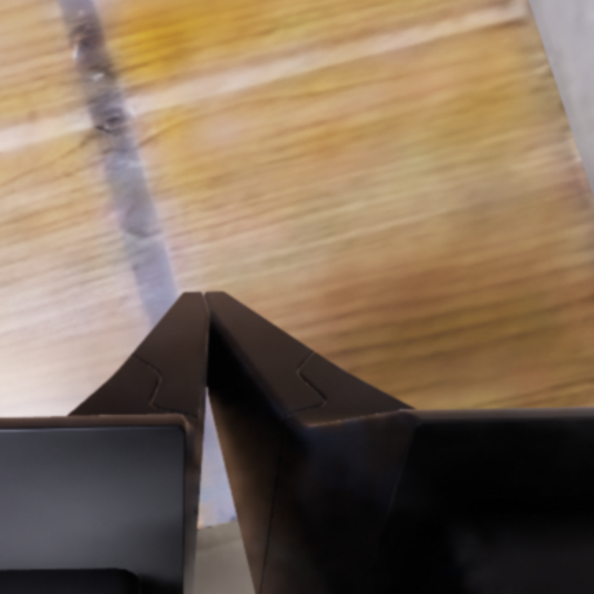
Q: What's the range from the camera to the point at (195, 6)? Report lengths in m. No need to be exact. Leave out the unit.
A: 0.29
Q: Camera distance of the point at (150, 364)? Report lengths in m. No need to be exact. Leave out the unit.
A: 0.07
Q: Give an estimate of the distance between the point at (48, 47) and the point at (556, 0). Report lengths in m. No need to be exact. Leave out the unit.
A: 0.26
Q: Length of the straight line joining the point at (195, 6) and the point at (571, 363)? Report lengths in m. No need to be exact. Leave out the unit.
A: 0.26
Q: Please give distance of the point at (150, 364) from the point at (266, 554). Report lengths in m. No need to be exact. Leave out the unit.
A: 0.03
